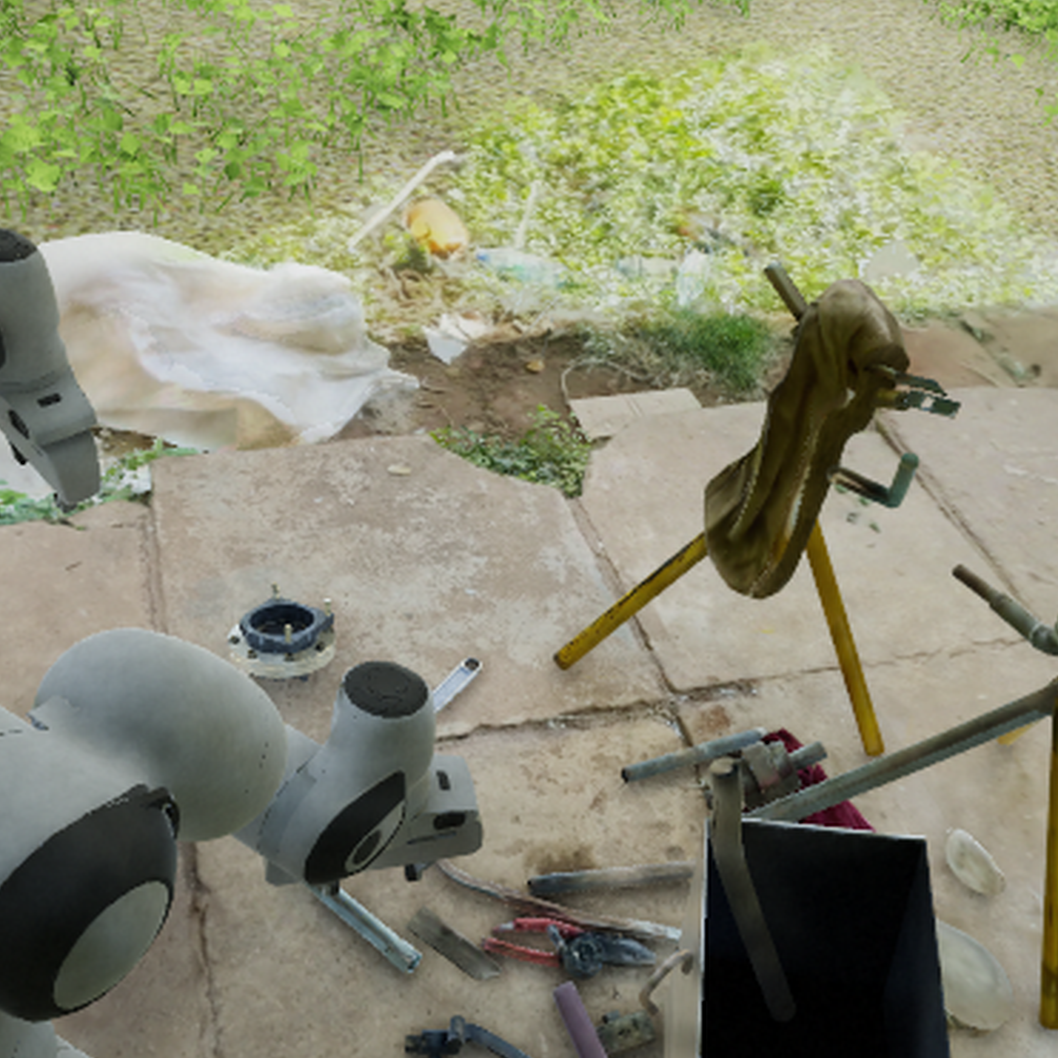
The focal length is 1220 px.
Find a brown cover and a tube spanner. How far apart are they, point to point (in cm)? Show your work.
Brown cover: pixel (831, 343), depth ≈ 127.8 cm
Tube spanner: pixel (394, 951), depth ≈ 127.3 cm
Gap across the image ≈ 78.4 cm
Depth gap = 127.8 − 127.3 = 0.5 cm
Total distance = √(gap across the image² + depth gap²) = √(78.4² + 0.5²) = 78.4 cm
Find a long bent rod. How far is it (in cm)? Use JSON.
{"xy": [742, 888], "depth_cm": 106.9}
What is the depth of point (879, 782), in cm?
136.8
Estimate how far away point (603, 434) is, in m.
2.312
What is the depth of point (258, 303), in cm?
221.2
